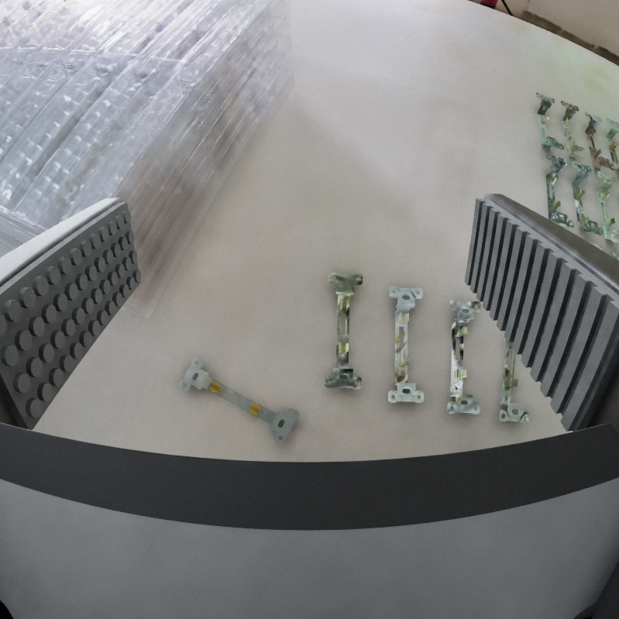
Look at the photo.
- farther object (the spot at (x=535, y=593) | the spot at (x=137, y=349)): spot at (x=137, y=349)
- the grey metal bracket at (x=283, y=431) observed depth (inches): 12.4
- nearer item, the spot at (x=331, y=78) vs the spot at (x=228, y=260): spot at (x=228, y=260)
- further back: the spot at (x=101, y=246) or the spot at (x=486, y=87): spot at (x=486, y=87)
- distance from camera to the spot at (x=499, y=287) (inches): 3.0
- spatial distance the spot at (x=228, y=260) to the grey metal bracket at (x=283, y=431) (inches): 6.9
